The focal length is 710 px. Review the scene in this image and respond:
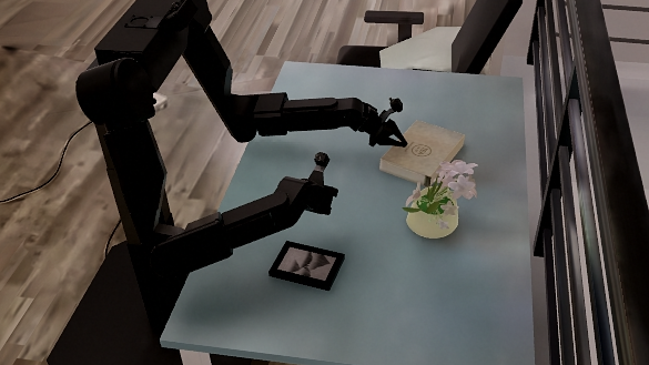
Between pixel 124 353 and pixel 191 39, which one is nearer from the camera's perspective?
pixel 191 39

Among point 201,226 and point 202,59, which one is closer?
point 201,226

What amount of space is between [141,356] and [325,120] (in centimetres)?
89.5

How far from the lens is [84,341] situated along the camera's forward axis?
2.150m

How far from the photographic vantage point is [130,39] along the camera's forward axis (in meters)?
1.527

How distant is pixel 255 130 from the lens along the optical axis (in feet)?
6.411

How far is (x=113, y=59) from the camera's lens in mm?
1505

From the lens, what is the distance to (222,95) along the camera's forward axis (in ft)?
6.201

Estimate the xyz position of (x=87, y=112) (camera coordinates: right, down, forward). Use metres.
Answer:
(-0.484, -0.143, 1.443)

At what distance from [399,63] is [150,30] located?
157.2cm

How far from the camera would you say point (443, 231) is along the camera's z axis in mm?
1732

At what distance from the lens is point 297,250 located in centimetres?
171.3

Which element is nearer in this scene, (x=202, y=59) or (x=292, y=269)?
(x=292, y=269)

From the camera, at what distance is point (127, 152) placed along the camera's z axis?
4.779 ft

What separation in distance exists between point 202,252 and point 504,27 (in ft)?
5.037

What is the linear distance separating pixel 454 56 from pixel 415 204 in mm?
1366

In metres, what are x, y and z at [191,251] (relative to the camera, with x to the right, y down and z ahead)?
(-0.279, 0.144, 1.483)
